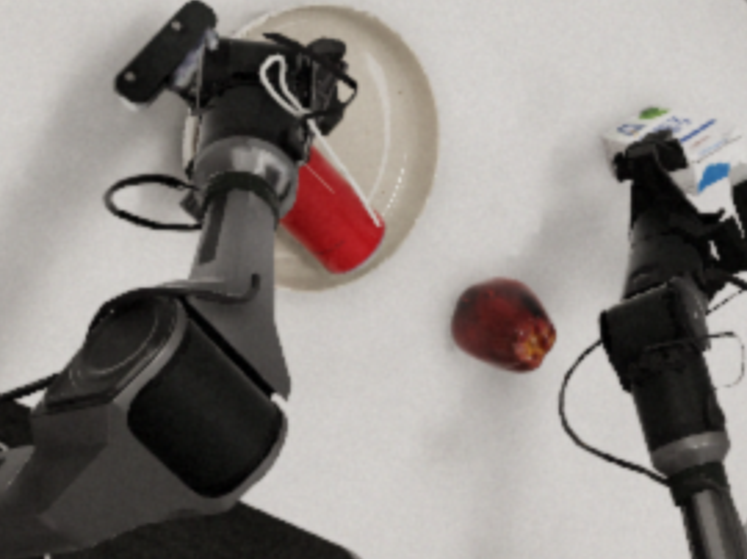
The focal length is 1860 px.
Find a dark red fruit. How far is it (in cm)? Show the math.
Pixel: (482, 325)
Endpoints: (456, 299), (553, 347)
Span in pixels = √((553 − 456)² + (347 − 299)²) = 108 px
Real span ≈ 8.7 cm
Distance from the camera = focal length × real span ÷ span in pixels = 1860 × 8.7 ÷ 108 = 149.8 cm
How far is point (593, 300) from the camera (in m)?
1.58
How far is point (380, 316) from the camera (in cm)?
144.0
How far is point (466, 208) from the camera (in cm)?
146.9
